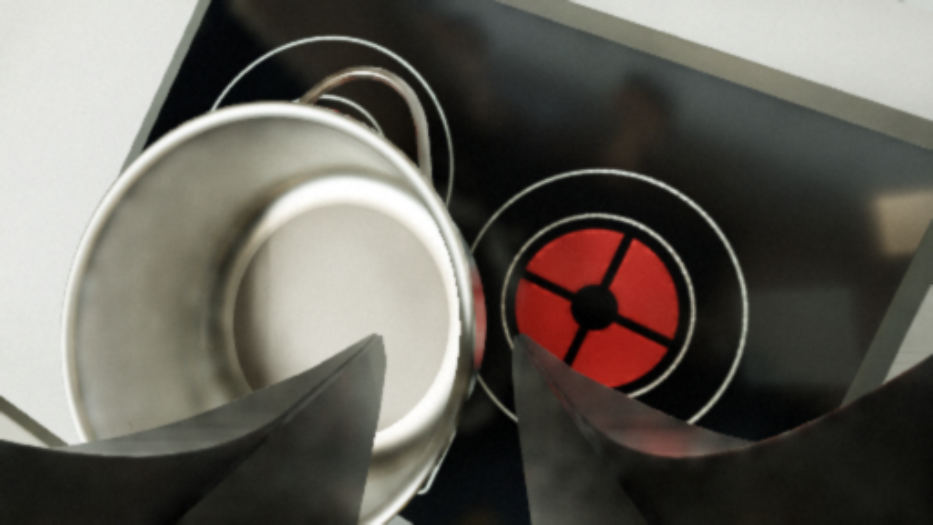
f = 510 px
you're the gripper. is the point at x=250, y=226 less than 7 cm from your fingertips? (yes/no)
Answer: No
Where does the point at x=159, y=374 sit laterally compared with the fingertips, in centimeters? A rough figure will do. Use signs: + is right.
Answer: -10
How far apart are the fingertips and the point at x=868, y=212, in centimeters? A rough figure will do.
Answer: 13
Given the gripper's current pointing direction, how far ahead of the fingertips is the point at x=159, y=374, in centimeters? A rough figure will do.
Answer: 2
